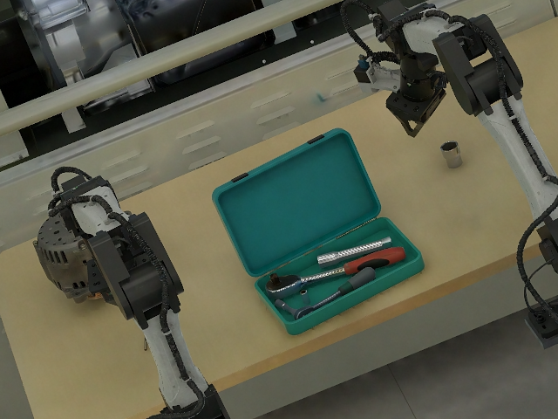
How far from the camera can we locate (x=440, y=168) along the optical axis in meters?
4.518

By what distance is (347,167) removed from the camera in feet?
14.424

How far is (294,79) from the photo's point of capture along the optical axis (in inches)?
188.66

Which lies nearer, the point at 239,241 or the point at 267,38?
the point at 239,241

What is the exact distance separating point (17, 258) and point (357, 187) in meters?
0.672

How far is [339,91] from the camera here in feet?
15.812

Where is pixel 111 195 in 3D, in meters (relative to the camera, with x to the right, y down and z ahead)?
(-0.245, -0.020, 3.902)

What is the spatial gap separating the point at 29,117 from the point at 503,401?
1142 mm

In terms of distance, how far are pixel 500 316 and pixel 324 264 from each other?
861 mm

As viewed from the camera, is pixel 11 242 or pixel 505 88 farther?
pixel 11 242

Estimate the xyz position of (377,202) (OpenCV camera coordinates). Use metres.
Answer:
(0.162, -0.011, 4.398)

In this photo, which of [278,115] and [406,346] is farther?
[406,346]

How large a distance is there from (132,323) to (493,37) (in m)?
0.836

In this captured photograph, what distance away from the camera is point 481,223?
14.253 feet

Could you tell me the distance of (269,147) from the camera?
15.567 ft

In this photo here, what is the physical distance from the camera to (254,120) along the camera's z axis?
189.54 inches

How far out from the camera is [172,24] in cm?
479.2
